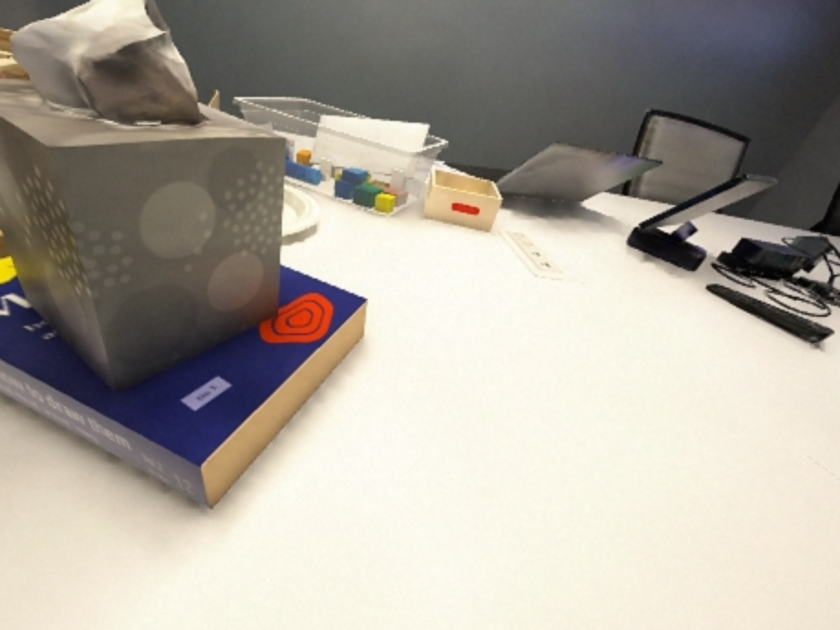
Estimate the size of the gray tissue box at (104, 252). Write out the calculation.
Real size ≈ 13.3 cm
Edges: (99, 376), (111, 121)
Apparent size = √((111 − 99)² + (376 − 121)²) = 255 px
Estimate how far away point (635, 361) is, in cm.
42.6
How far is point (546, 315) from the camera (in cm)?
46.9
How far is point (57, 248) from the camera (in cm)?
16.9
